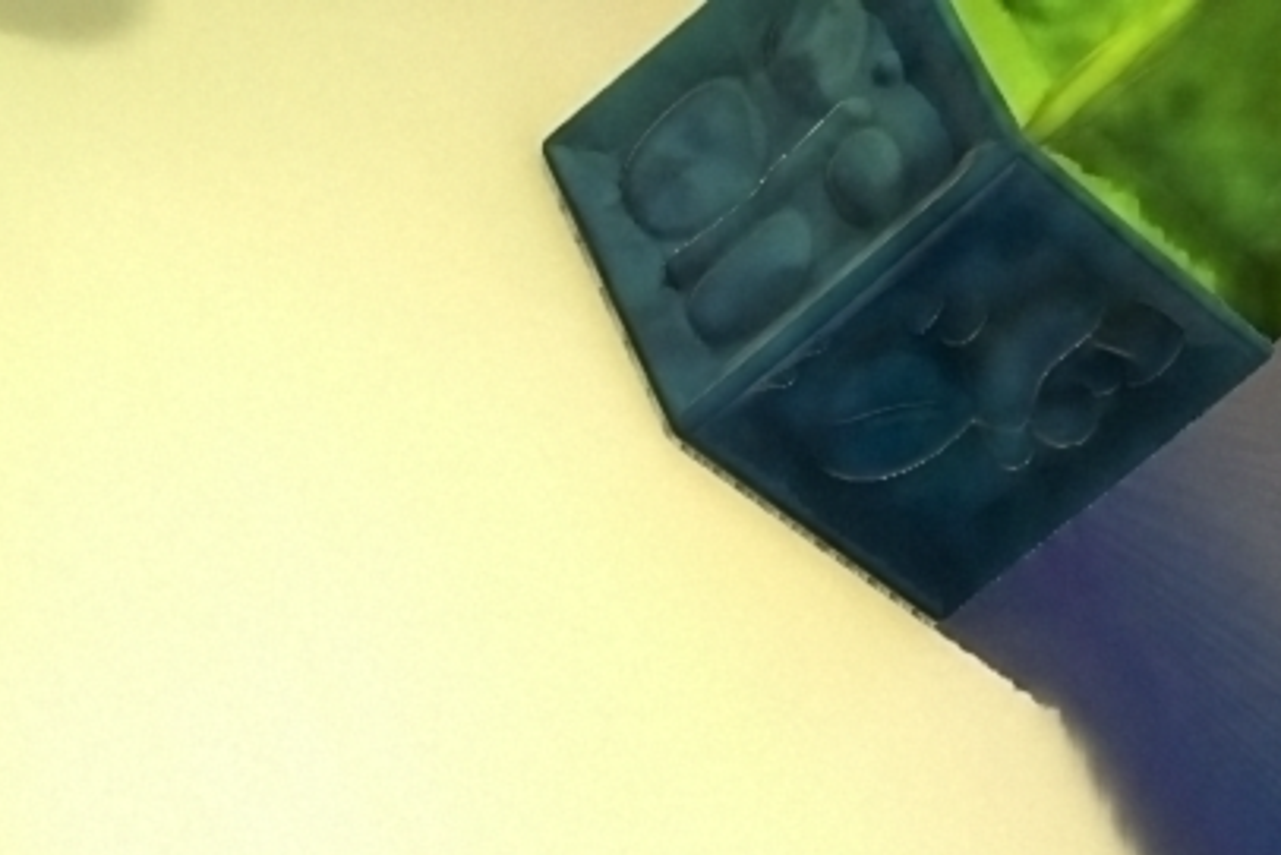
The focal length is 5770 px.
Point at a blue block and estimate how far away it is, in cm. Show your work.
Location: (749, 190)
Opposite edges: (650, 50), (1088, 506)
Span in the image = √((1088 − 650)² + (506 − 50)²) = 632 px
Physical span ≈ 7.6 cm
Depth = focal length × physical span ÷ span in the image = 5770 × 7.6 ÷ 632 = 69.4 cm
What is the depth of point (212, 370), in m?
0.56
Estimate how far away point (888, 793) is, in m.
0.64
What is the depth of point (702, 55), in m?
0.69
